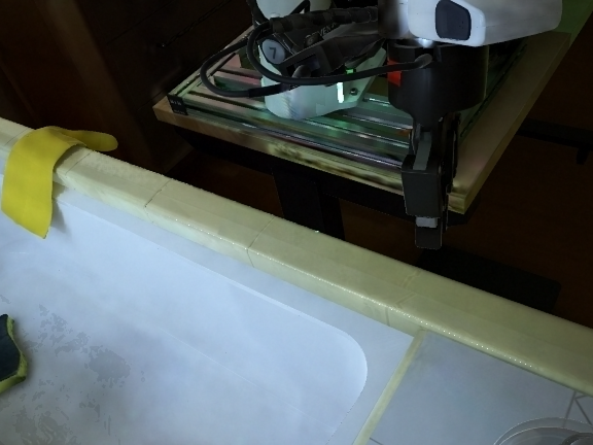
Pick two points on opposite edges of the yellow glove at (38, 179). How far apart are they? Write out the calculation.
True size ≈ 15.9 cm
Edge pixels: (9, 217), (77, 130)
Size in pixels = √((77 − 9)² + (217 − 130)²) = 110 px
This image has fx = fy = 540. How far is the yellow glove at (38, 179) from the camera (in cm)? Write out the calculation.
Depth = focal length × true size / size in pixels = 540 × 15.9 / 110 = 78.1 cm
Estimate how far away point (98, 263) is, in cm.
77.0
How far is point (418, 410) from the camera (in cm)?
40.8
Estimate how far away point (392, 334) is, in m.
0.48
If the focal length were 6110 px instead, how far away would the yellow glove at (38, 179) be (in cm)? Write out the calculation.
Depth = focal length × true size / size in pixels = 6110 × 15.9 / 110 = 883.2 cm
